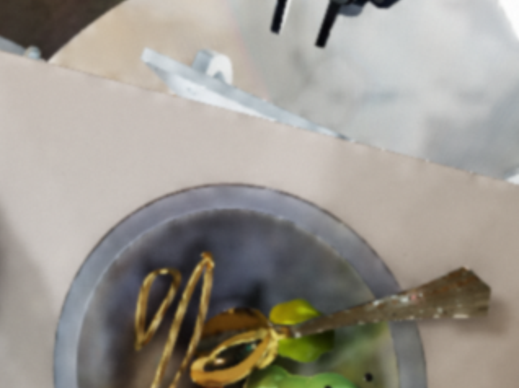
Which has the lower depth value, the golden-yellow looped band seen at x=198, y=364 or the utensil?

the utensil

Looking at this picture, how long is the golden-yellow looped band seen at x=198, y=364, in mm?

44 mm

